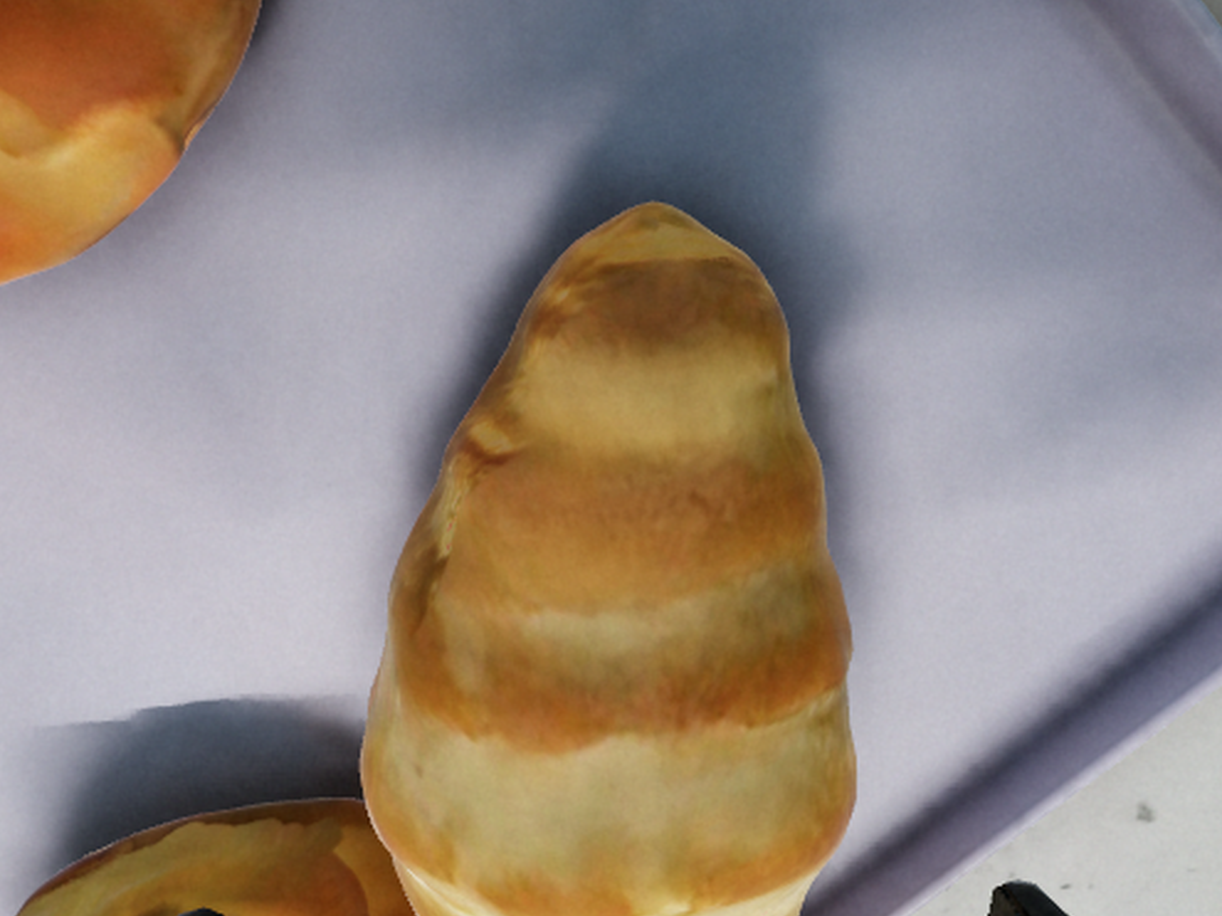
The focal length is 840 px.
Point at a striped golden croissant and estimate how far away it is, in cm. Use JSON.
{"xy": [623, 833], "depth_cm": 9.5}
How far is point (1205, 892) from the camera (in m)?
0.160
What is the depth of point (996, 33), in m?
0.106
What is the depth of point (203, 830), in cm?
13.6
